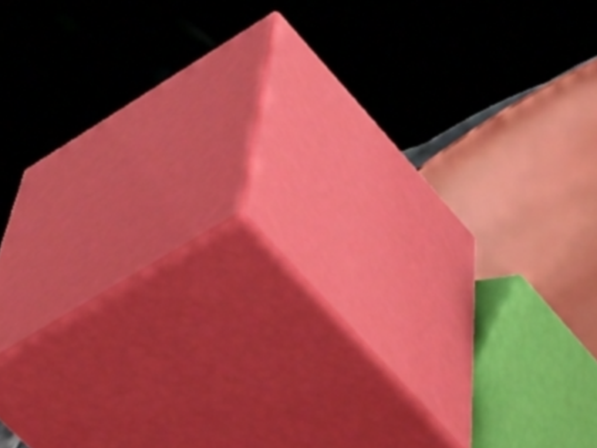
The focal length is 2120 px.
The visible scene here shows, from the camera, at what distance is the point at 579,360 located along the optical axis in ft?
1.03

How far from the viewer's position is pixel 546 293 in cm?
39.5

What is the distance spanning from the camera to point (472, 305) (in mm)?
310

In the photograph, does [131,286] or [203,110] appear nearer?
[131,286]

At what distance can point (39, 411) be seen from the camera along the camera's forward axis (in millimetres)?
286

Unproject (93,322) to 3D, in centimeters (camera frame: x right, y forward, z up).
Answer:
(-2.7, 27.6, -1.3)

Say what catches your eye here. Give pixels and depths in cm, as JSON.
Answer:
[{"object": "red cube", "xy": [235, 192], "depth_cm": 26.9}]

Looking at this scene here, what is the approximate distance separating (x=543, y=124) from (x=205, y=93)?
0.12 m

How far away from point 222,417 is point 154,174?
35 mm

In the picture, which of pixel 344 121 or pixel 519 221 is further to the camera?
pixel 519 221

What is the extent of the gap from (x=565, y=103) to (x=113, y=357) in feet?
0.48

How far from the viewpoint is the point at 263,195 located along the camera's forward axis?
271mm

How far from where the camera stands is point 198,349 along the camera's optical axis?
0.28m

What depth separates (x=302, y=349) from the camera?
10.85 inches

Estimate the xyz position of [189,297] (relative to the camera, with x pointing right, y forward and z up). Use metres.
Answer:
(-0.014, 0.272, -0.009)

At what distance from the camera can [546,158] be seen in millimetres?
403

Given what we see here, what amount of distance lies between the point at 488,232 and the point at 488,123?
0.068ft

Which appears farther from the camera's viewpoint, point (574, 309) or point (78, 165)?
point (574, 309)
